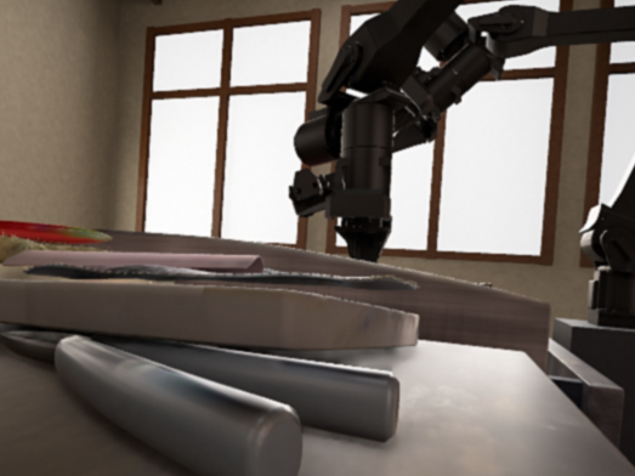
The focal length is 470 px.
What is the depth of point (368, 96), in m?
0.508
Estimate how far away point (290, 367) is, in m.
0.120
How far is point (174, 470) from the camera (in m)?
0.092
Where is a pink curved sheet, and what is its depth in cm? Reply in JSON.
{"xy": [119, 259], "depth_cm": 18.8}
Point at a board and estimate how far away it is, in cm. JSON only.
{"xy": [273, 321], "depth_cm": 12.7}
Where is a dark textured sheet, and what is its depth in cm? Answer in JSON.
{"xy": [292, 278], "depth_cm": 15.2}
